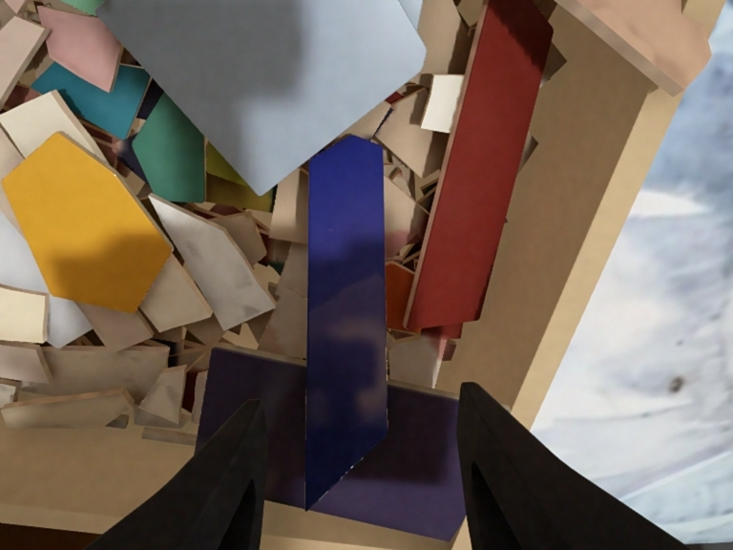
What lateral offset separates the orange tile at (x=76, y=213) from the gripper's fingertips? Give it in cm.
About 9.1 cm left, I think.
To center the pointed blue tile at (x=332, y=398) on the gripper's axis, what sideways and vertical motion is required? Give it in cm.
To center the pointed blue tile at (x=332, y=398) on the tool axis, the gripper moves 0.8 cm left and 2.8 cm down.
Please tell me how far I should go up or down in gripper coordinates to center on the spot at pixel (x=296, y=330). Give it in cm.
The up/down offset of the spot at pixel (x=296, y=330) from the tool axis, in gripper coordinates, is 5.6 cm down.
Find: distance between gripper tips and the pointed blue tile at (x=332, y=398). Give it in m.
The pointed blue tile at (x=332, y=398) is 0.045 m away.
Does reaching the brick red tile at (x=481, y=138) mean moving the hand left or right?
I'm going with right.
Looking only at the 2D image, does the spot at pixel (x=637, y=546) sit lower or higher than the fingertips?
In the 2D image, the spot at pixel (x=637, y=546) appears lower than the fingertips.
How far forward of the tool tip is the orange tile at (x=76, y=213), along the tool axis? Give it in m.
The orange tile at (x=76, y=213) is 0.086 m ahead.
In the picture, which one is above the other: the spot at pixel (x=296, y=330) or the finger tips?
The spot at pixel (x=296, y=330) appears above the finger tips in the picture.
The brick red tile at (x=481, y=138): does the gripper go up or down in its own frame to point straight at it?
To aim directly at the brick red tile at (x=481, y=138), the end effector must shift, in its own frame, up.
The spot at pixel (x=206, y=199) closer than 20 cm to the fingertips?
yes
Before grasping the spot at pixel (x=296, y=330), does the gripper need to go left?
yes
